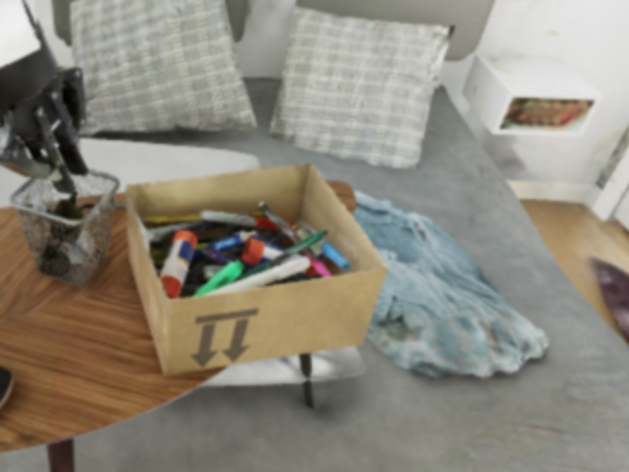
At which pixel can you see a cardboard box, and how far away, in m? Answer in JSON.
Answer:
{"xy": [316, 301], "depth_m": 0.640}

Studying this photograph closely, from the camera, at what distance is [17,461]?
992mm

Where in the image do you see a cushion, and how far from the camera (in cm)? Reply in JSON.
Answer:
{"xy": [390, 72], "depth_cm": 196.9}

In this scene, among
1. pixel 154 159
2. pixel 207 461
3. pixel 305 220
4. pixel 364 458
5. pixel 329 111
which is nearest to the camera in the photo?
pixel 305 220

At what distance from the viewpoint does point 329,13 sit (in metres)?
2.033

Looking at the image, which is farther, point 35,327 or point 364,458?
point 364,458

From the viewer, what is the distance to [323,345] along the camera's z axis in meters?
0.694

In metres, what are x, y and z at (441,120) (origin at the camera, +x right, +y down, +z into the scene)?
(0.405, -0.382, 2.306)

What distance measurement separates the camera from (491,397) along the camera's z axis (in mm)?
1340

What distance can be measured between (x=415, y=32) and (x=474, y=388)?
115.0 cm

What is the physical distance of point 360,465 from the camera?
44.73 inches

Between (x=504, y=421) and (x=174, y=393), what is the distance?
2.844ft

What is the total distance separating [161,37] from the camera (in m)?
1.694

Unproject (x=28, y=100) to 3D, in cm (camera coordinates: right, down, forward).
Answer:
(-25.6, -12.3, 53.1)

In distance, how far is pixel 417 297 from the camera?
147.7 centimetres

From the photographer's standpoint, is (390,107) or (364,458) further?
(390,107)

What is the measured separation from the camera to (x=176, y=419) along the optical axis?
1.128m

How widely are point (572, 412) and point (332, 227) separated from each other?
852 mm

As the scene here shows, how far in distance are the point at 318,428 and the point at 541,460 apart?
409 millimetres
